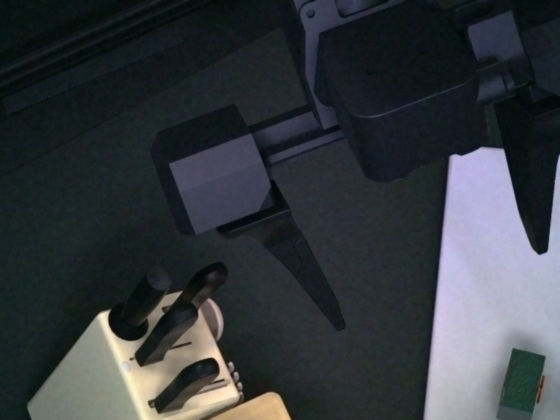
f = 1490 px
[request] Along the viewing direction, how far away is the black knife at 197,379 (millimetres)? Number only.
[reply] 787
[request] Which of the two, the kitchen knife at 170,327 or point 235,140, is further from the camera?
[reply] kitchen knife at 170,327
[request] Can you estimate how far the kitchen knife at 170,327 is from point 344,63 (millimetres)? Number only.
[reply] 305
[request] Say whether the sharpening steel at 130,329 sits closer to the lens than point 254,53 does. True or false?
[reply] True.
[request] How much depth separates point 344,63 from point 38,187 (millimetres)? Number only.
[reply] 486
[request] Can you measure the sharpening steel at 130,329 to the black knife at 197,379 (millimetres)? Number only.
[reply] 68
